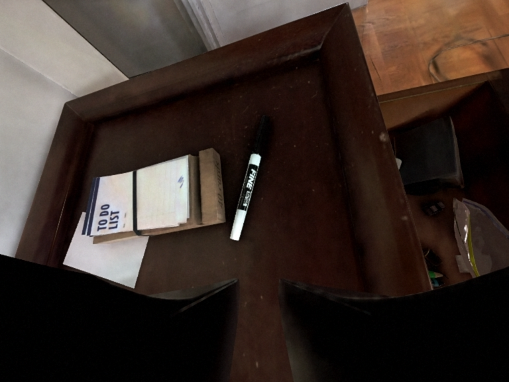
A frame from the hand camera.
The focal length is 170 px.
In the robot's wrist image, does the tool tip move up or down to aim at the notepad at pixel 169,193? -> up
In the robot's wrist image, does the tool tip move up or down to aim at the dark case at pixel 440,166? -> up
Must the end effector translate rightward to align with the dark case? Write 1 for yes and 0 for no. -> 1
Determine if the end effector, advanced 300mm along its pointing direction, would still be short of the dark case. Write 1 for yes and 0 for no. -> 0
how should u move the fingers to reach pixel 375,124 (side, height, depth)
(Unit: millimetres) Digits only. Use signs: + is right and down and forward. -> (96, -81, 82)
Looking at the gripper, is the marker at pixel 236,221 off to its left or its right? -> left
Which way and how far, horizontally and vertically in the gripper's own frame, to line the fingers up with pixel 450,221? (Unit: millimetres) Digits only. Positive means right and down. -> (244, 31)
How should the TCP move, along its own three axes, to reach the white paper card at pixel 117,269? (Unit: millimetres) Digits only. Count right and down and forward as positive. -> (-163, 77, 96)
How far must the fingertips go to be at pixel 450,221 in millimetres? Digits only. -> 276
